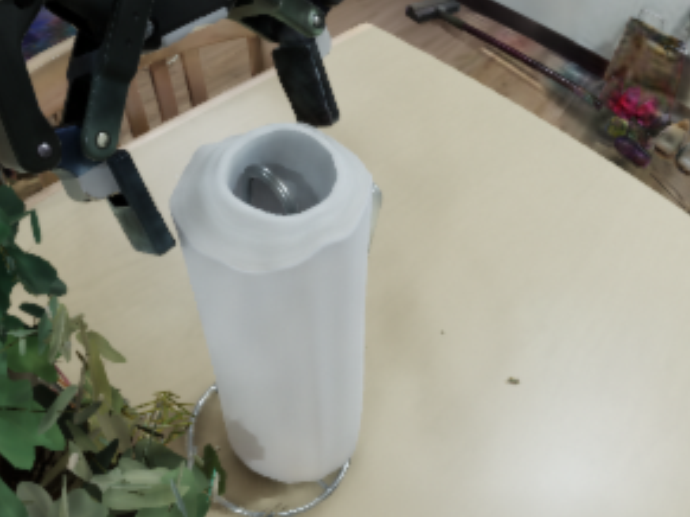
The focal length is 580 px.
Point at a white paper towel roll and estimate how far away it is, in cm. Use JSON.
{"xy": [307, 409], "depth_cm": 27.7}
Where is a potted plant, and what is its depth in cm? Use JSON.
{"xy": [77, 506], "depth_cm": 21.6}
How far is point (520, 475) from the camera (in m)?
0.387
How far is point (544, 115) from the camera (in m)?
1.900
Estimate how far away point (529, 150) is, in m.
0.654
